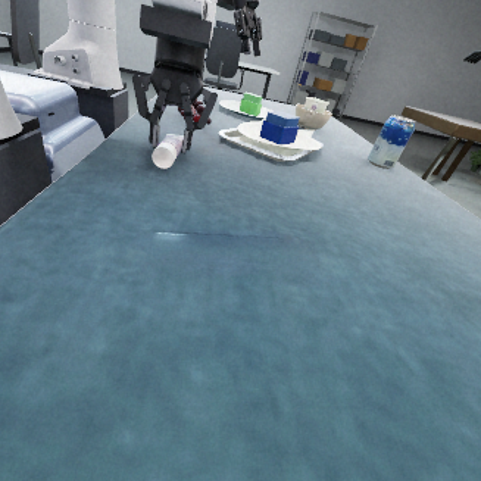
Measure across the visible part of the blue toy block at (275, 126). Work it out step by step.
Actual span ≈ 8.8 cm
Endpoints: (262, 122), (296, 133)
Span in the image = sqrt((296 - 262)^2 + (133 - 122)^2) = 36 px
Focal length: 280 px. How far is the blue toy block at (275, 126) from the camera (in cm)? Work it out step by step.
Depth = focal length * actual span / span in the image = 280 * 8.8 / 36 = 68.4 cm
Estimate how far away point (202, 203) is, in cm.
37.2
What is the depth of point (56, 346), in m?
0.181
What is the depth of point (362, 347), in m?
0.228
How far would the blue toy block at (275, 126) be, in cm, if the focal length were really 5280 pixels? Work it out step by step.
Depth = focal length * actual span / span in the image = 5280 * 8.8 / 36 = 1290.7 cm
